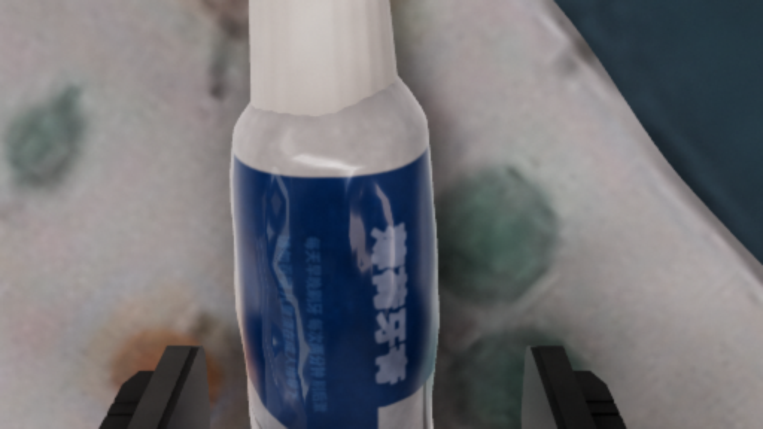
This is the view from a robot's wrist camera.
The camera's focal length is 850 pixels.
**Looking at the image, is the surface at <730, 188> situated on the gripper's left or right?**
Should be right.

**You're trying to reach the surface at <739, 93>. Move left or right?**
Right, judging by the image.

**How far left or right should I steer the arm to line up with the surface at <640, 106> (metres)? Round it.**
I'd say 0.06 metres right.

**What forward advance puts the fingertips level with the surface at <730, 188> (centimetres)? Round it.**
About 2 centimetres, forward only.

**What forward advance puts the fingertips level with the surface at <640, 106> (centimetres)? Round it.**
I'd say 2 centimetres.

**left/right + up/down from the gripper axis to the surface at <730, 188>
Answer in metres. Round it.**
Move the gripper 0.08 metres right and 0.04 metres up.

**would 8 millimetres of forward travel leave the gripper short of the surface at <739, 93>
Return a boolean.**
True

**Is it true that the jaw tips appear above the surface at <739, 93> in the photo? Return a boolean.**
False.

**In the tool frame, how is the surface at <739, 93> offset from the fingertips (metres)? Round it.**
Measured from the fingertips in the end effector's frame, the surface at <739, 93> lies 0.08 metres right, 0.06 metres up and 0.02 metres forward.

